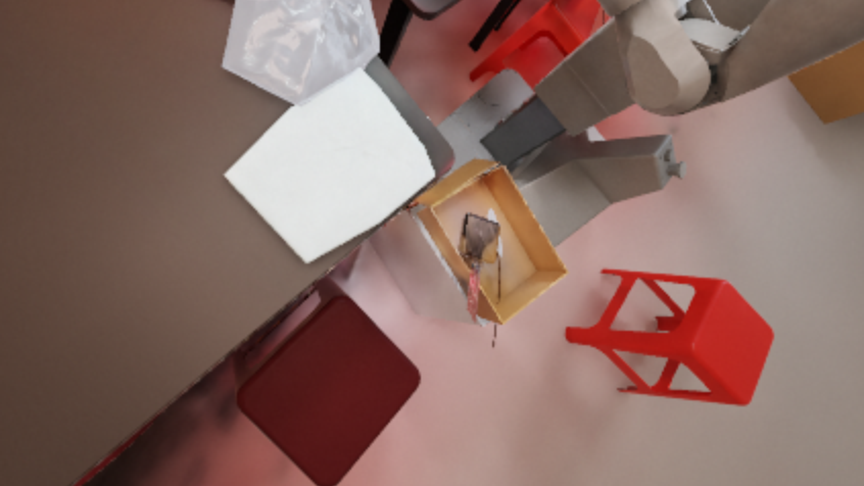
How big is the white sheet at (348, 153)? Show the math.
True span ≈ 24.2 cm
Endpoints: (267, 221), (397, 114)
Apparent span = √((397 − 267)² + (221 − 114)²) = 168 px
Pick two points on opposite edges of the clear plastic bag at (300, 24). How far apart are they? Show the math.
True span ≈ 20.3 cm
Endpoints: (232, 10), (379, 40)
Apparent span = √((379 − 232)² + (40 − 10)²) = 150 px
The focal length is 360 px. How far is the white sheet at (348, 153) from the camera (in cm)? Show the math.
Distance from the camera = focal length × true span ÷ apparent span = 360 × 24.2 ÷ 168 = 51.9 cm
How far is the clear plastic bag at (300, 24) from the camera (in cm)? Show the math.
Distance from the camera = focal length × true span ÷ apparent span = 360 × 20.3 ÷ 150 = 48.7 cm
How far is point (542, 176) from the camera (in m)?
1.005
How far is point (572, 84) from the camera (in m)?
0.797
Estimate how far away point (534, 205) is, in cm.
102.2
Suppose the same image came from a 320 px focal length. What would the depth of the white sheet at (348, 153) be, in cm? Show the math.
Distance from the camera = focal length × true span ÷ apparent span = 320 × 24.2 ÷ 168 = 46.1 cm
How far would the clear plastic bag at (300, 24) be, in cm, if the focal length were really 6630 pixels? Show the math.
Distance from the camera = focal length × true span ÷ apparent span = 6630 × 20.3 ÷ 150 = 897.3 cm
